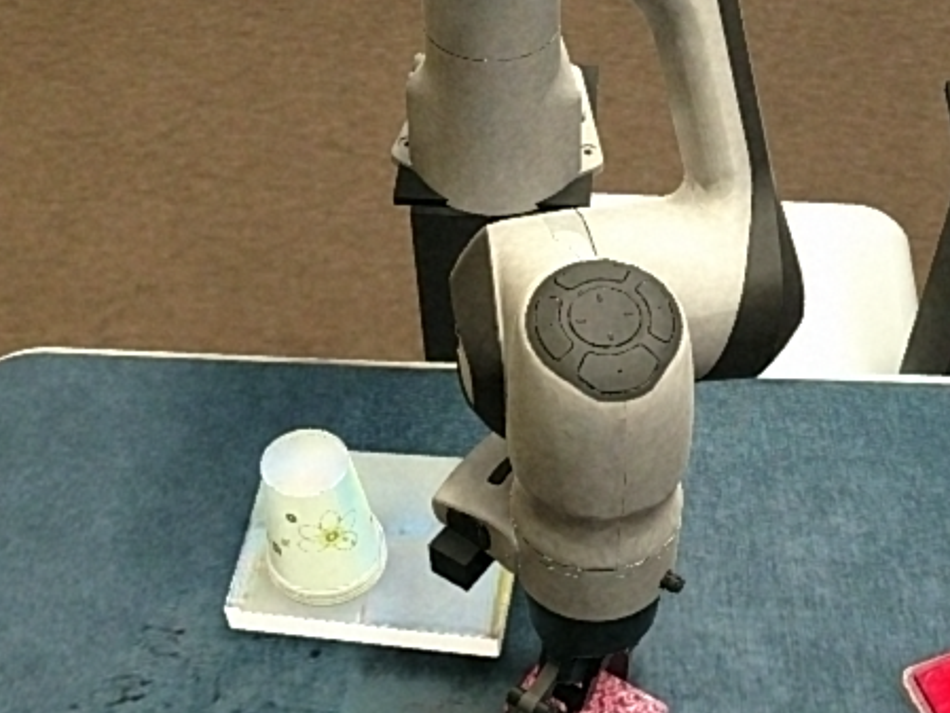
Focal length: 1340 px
the white paper cups @ (335, 527) width (mm) = 66
the white paper cups @ (335, 527) overall length (mm) = 108
camera-to-white paper cups @ (335, 527) distance (mm) = 832
